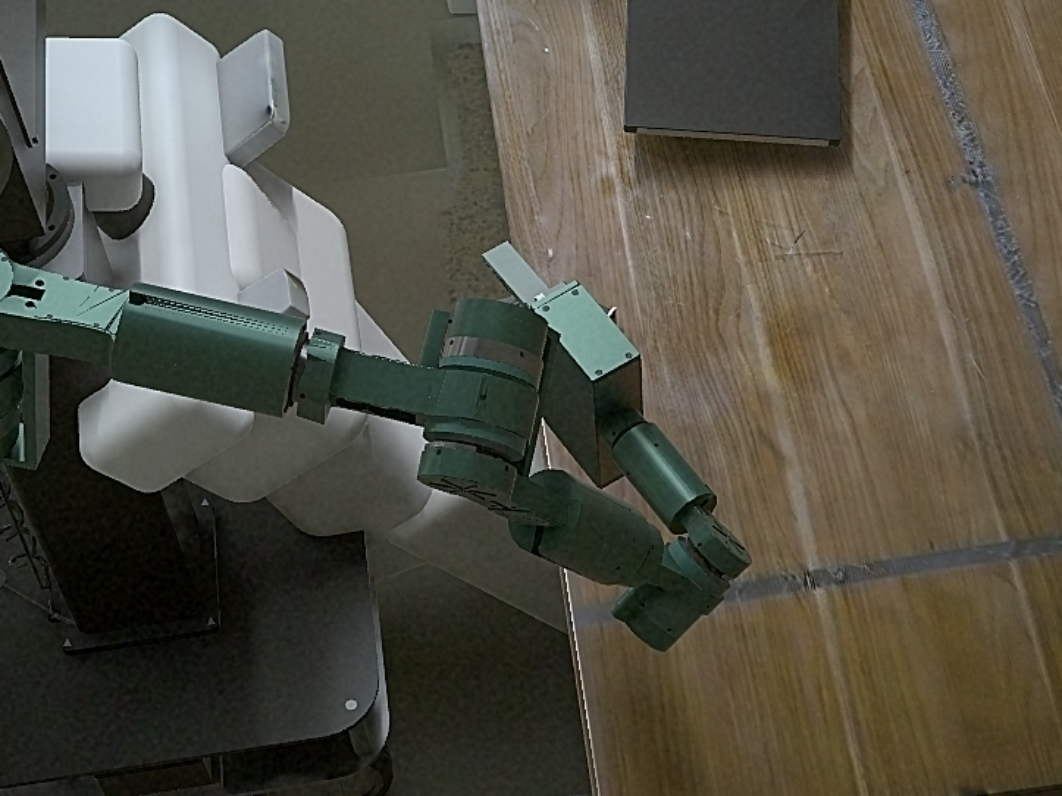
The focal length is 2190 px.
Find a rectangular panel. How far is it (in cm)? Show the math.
Position in the image: (691, 46)
Endpoints: (625, 27), (838, 33)
Size in the image = √((838 - 625)² + (33 - 27)²) = 213 px
Physical size ≈ 21.8 cm
Distance = focal length · physical size / size in the image = 2190 · 21.8 / 213 = 224.1 cm
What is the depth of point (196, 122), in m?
2.252
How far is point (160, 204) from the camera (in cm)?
215.6
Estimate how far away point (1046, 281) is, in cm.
210.2
